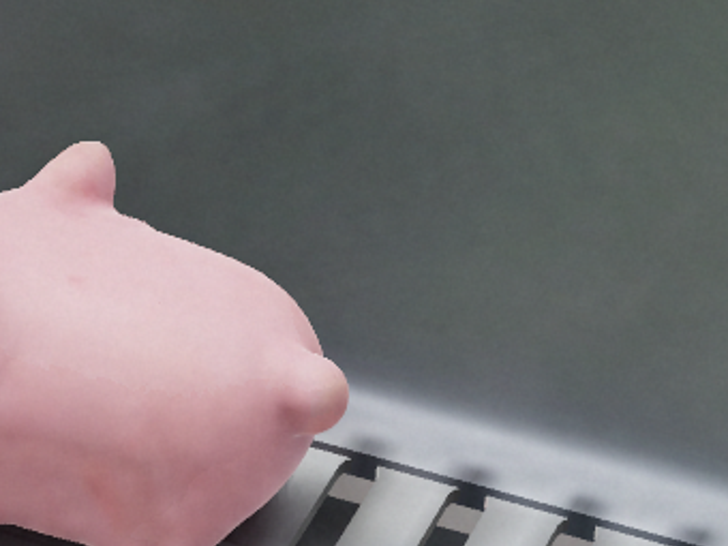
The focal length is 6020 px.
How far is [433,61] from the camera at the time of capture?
627 millimetres

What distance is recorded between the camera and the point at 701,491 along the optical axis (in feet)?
1.871

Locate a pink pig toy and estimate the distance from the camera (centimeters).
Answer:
(155,450), 54.1 centimeters

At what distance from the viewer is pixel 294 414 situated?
543mm

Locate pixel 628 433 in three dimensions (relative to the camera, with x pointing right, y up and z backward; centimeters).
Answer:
(2.5, -1.5, -57.7)

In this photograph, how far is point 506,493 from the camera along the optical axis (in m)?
0.568

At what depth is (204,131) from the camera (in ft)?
2.014

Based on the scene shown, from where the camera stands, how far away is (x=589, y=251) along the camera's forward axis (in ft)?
1.971

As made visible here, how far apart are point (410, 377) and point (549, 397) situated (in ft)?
0.045

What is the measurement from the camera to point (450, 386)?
58.1 centimetres

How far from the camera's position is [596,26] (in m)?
0.634

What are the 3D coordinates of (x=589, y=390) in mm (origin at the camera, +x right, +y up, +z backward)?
(22, -11, -582)
